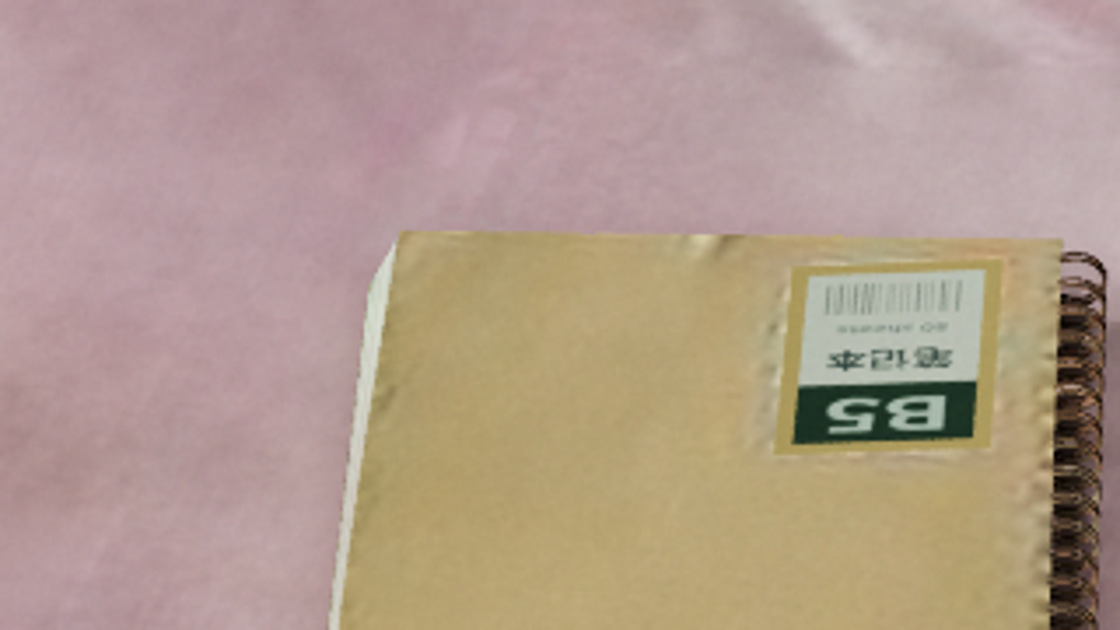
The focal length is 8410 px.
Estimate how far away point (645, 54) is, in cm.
178.9
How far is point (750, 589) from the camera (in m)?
1.636
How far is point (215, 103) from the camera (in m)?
1.794
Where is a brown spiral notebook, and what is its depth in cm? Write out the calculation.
Position in the image: (614, 554)
Edges: (332, 597), (1098, 607)
Size in pixels = √((1098 − 332)² + (607 − 597)²) = 766 px
True size ≈ 14.8 cm
Distance = focal length × true size ÷ size in pixels = 8410 × 14.8 ÷ 766 = 162.5 cm
